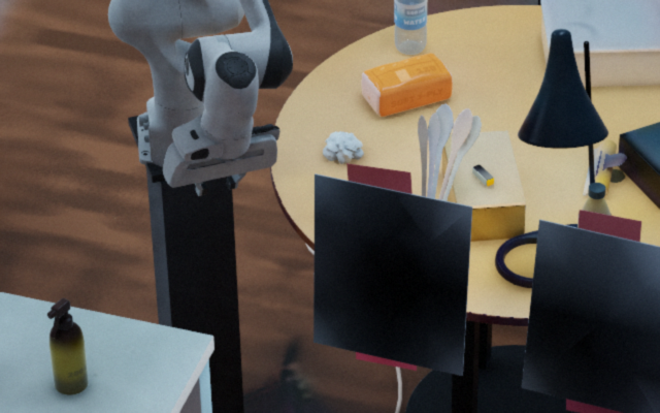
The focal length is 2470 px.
Give me the depth of the spray bottle at (72, 359).

13.9 ft

Which sits closer to the camera, the clear water bottle at (407, 39) or the surface at (556, 86), in this frame?

The surface at (556, 86)

What distance separates the orange tissue pack at (403, 91) from the camera?

16.2 ft

Is the white utensil at (465, 123) less than 30 ft from the camera?

Yes

Depth reading at the surface at (576, 0)?

16.8 ft

